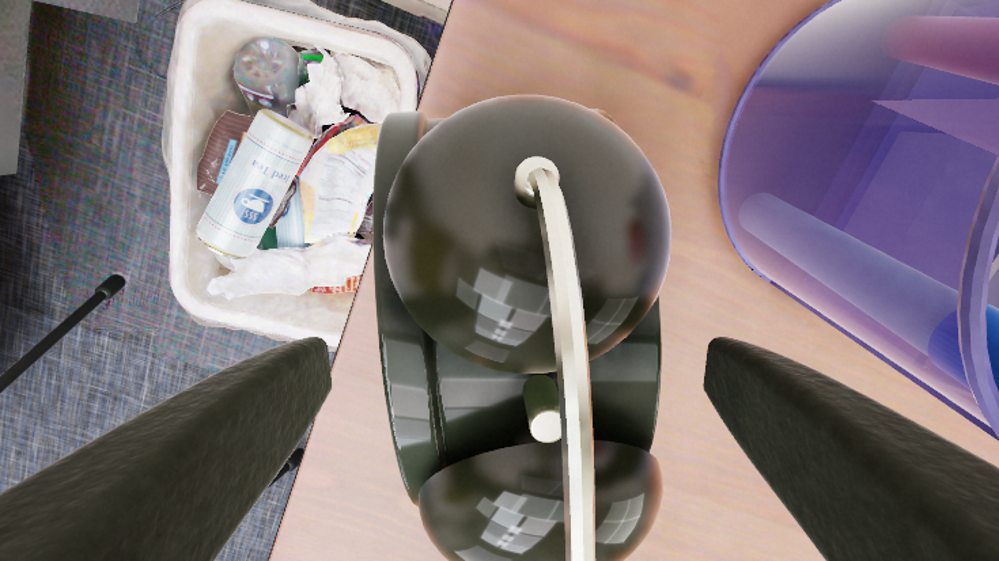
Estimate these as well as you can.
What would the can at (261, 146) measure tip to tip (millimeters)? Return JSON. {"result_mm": 151}
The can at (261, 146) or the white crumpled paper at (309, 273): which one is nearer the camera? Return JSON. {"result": "can"}
